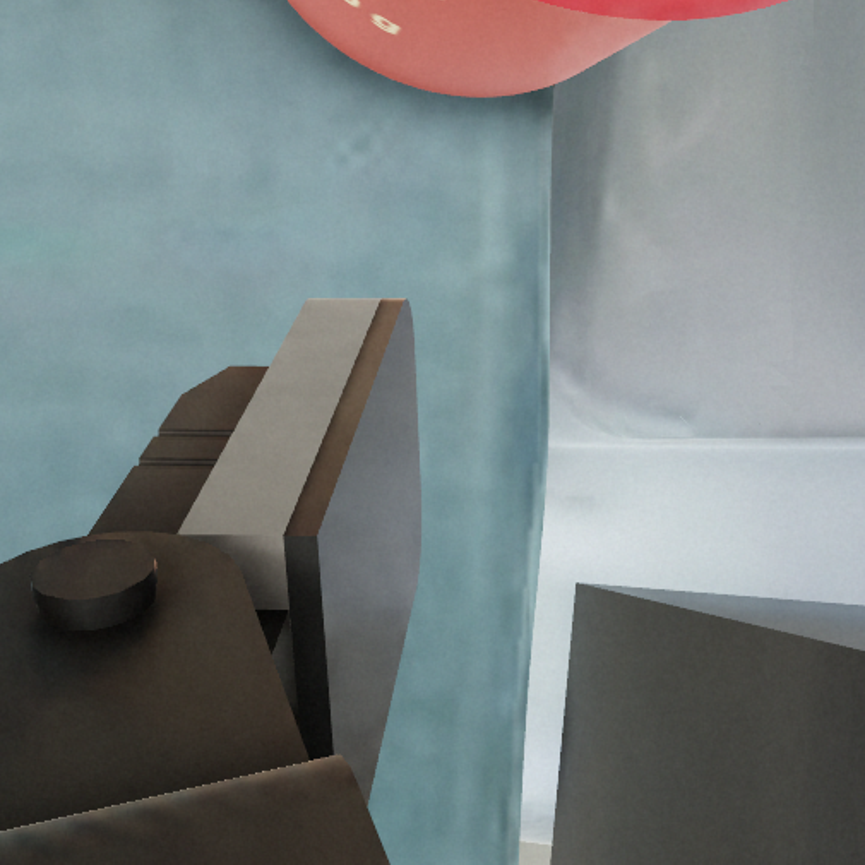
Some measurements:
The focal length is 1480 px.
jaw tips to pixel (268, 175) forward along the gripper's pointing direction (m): 0.177
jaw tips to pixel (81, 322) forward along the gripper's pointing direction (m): 0.156
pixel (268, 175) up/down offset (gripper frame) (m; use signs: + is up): -0.027
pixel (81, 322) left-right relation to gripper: left
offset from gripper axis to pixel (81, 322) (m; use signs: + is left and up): [+0.103, -0.049]
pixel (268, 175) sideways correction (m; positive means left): +0.072
